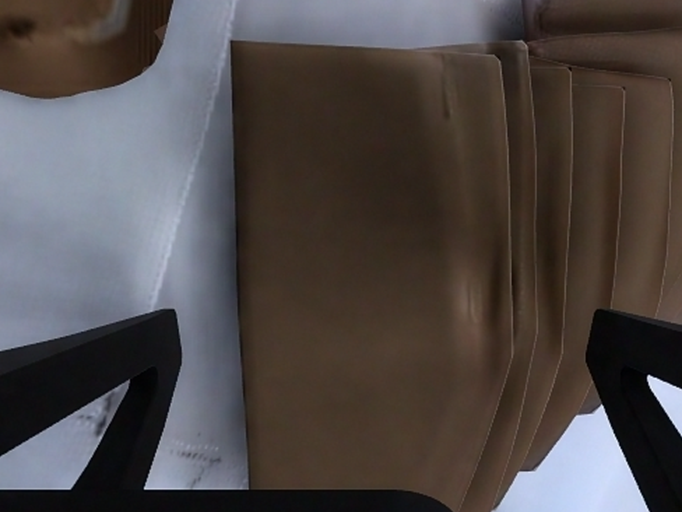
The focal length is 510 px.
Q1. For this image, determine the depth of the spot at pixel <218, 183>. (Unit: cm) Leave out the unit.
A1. 12.4

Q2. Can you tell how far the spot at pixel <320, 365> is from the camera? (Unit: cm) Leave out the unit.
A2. 12.6

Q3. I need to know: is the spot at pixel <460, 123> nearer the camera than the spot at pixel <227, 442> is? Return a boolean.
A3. True

